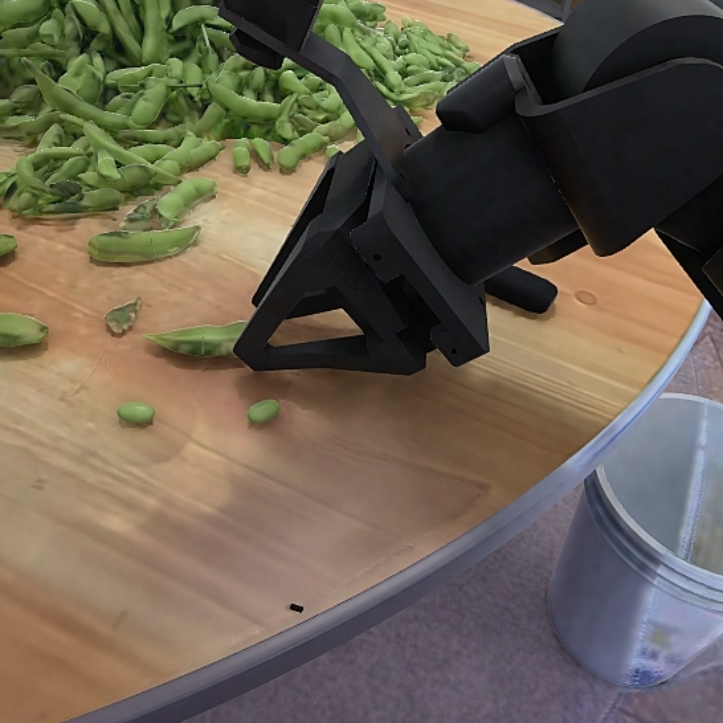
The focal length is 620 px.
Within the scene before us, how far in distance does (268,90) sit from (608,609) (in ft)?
2.464

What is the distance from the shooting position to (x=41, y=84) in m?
0.391

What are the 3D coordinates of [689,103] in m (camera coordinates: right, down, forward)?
(0.091, -0.071, 0.171)

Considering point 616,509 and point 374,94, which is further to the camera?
point 616,509

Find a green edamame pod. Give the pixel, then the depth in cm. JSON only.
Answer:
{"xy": [12, 337], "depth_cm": 27.3}

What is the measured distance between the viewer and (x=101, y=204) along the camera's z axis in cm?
36.2

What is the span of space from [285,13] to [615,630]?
0.875m

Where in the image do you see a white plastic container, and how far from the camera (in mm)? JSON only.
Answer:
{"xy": [634, 608], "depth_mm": 764}

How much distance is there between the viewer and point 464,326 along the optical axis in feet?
0.689

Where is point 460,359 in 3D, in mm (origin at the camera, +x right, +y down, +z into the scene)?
(35, -1, 219)

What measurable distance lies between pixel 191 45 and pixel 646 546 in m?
0.660

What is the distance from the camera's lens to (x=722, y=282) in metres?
0.194

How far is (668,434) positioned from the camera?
0.902 metres

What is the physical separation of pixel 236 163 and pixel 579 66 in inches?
10.51

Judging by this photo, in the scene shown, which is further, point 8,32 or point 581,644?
point 581,644

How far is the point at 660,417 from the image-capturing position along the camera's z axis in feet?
2.893

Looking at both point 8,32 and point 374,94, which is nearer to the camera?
point 374,94

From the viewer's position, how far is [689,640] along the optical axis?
766mm

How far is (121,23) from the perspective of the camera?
1.419 feet
